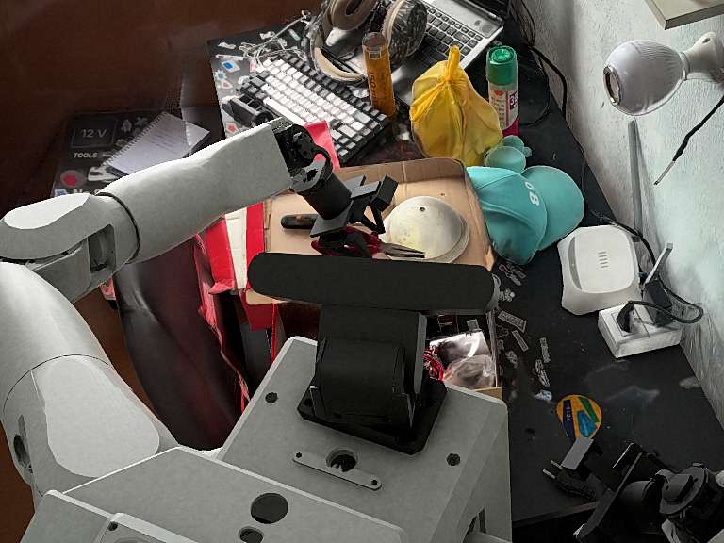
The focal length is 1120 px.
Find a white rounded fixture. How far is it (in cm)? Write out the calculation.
Position in the image: (635, 64)
Opposite edges: (605, 88), (682, 63)
Apparent size = √((682 − 605)² + (88 − 63)²) = 81 px
Actual size ≈ 10.4 cm
Depth = focal length × actual size ÷ apparent size = 1120 × 10.4 ÷ 81 = 143.8 cm
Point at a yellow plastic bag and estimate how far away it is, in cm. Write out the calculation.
Position in the image: (455, 106)
Opposite edges: (413, 138), (482, 97)
Apparent size = √((482 − 413)² + (138 − 97)²) = 80 px
Actual size ≈ 14.5 cm
Depth = focal length × actual size ÷ apparent size = 1120 × 14.5 ÷ 80 = 203.0 cm
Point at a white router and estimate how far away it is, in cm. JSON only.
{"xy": [586, 283], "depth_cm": 181.7}
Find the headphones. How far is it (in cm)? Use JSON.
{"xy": [355, 9], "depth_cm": 223.5}
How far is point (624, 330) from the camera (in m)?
1.727
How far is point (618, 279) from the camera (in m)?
1.812
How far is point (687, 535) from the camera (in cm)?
116.0
